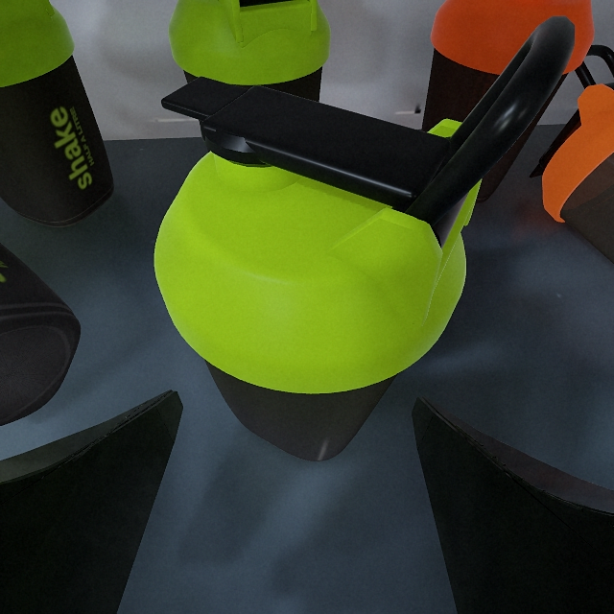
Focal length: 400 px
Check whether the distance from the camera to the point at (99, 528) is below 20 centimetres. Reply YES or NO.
YES

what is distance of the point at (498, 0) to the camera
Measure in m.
about 0.199 metres

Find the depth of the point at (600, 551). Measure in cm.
about 5.7 centimetres

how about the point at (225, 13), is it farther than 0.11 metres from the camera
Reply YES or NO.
YES

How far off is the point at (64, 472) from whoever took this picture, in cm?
about 8.3 centimetres

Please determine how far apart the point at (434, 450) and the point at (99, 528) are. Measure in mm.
about 95 millimetres

